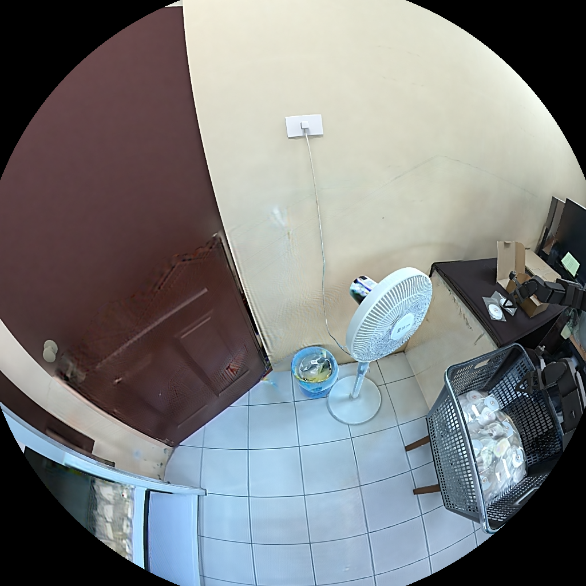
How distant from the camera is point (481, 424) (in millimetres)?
465

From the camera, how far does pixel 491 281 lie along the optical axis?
77.3cm

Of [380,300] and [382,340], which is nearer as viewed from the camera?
[380,300]

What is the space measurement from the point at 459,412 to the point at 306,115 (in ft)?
3.300

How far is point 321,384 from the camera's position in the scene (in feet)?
3.546

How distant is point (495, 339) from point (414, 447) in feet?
2.263

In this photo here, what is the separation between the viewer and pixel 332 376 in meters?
1.103

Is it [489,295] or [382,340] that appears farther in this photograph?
[489,295]

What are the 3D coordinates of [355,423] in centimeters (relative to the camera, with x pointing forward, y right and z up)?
(107.5, 36.4, -76.3)

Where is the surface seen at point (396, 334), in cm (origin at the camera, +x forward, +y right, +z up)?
(61.4, 32.2, -12.9)

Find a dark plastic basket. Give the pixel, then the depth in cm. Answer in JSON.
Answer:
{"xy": [499, 375], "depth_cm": 56.4}

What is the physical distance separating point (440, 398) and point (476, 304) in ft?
1.421

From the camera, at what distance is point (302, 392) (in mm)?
1273

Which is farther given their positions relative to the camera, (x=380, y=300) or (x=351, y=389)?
(x=351, y=389)

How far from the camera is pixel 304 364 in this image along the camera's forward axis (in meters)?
1.208

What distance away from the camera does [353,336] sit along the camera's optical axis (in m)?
0.577

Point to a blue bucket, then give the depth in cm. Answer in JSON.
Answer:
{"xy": [317, 389], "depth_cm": 110.4}

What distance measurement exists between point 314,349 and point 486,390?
38.59 inches

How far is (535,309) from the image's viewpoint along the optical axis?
0.518 m
